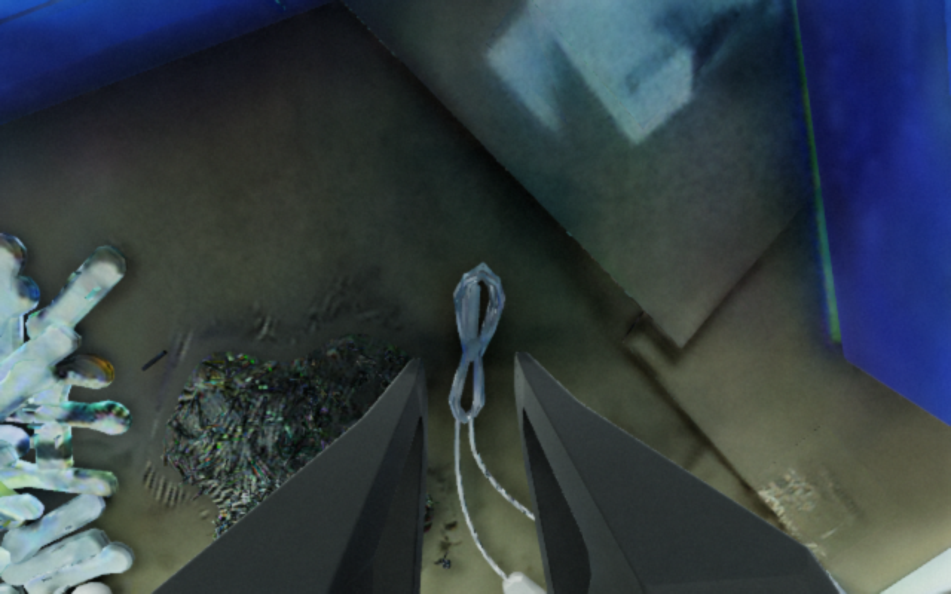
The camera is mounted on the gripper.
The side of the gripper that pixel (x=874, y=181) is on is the right.
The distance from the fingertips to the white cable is 2.2 centimetres.
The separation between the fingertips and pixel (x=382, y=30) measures 9.4 centimetres.
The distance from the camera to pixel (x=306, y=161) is 12.7 centimetres.
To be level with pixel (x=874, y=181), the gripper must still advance 1.2 centimetres.
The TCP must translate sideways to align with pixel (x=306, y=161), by 4.5 centimetres to the left.
